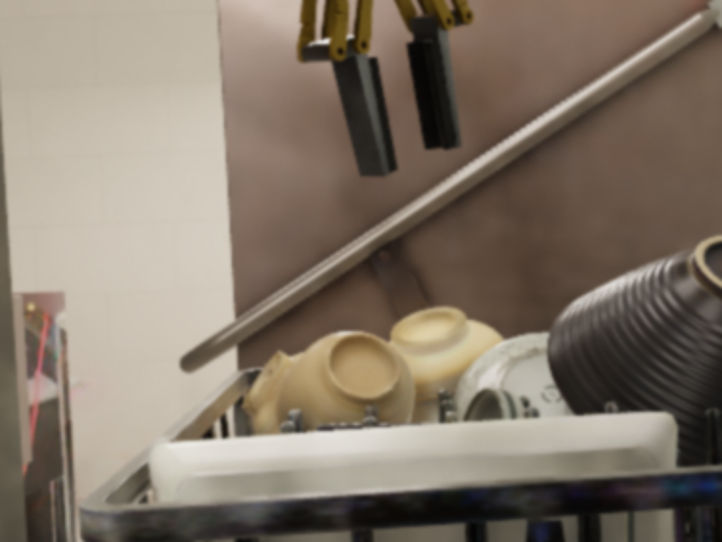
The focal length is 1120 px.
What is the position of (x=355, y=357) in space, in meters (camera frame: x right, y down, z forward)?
(-0.004, 0.060, 0.791)

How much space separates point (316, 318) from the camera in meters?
1.087

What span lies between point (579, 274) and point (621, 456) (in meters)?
0.572

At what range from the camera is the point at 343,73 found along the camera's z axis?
2.115 feet

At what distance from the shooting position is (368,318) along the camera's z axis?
1.083 m

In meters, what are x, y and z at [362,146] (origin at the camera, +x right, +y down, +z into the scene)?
(0.001, -0.073, 0.658)

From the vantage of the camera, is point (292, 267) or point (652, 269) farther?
point (292, 267)

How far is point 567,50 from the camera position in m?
1.068

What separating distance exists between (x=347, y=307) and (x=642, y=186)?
30.8 centimetres

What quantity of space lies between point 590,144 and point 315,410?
1.454ft

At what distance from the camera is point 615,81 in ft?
3.414

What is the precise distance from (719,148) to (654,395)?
0.431m

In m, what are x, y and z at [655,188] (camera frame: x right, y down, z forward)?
(0.285, -0.080, 1.064)

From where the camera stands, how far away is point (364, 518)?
1.474 ft

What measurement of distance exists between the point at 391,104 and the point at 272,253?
0.183 metres

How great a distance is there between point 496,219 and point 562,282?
88 millimetres

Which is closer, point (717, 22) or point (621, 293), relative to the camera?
point (621, 293)

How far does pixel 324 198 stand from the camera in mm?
1085

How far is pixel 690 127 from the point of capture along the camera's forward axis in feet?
3.483

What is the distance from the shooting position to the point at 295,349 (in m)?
1.088
